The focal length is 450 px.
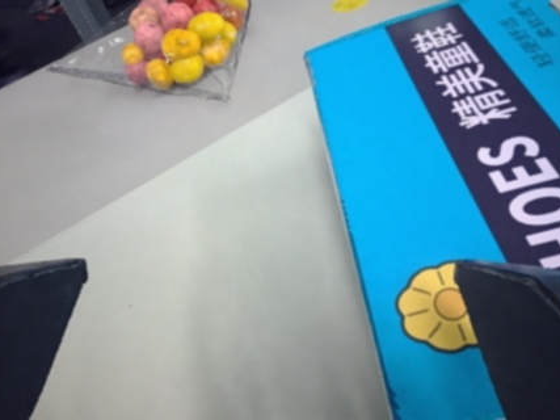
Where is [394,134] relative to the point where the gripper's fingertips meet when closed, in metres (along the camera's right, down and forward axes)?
(0.056, -0.049, 0.108)

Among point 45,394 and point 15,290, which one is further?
point 45,394

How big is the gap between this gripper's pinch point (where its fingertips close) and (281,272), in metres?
0.194

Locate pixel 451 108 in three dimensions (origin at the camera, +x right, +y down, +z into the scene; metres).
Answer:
(0.080, -0.047, 0.211)

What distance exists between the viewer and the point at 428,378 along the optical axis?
0.444 feet

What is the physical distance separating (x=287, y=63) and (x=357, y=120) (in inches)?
11.08

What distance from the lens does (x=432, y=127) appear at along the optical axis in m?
0.206

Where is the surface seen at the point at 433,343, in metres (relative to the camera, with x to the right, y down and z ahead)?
(0.048, 0.042, 0.142)

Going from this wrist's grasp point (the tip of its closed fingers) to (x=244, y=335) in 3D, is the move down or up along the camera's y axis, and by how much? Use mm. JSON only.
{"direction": "down", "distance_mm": 61}

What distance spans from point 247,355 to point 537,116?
191mm

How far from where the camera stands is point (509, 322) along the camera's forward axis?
7.7 cm

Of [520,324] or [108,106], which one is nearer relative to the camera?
[520,324]

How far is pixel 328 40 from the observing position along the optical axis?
1.622 feet

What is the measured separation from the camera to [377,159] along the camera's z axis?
204 millimetres

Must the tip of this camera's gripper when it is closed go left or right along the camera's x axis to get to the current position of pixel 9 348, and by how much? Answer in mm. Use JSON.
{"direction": "left", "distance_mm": 41}

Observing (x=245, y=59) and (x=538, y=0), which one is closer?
(x=538, y=0)

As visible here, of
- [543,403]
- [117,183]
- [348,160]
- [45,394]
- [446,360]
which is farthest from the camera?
[117,183]

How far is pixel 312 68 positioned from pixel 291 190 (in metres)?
0.102

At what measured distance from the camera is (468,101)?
0.211 metres

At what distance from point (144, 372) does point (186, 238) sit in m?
0.103

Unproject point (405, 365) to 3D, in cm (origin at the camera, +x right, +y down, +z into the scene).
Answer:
(3.9, 4.8, 14.0)

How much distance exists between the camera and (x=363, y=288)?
16.4 cm

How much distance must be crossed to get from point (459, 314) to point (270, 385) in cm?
13.3

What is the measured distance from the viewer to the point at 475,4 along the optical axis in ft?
0.869

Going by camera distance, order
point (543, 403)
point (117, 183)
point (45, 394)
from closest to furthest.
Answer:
1. point (543, 403)
2. point (45, 394)
3. point (117, 183)

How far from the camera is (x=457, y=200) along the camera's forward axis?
6.91 inches

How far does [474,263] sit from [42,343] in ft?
0.282
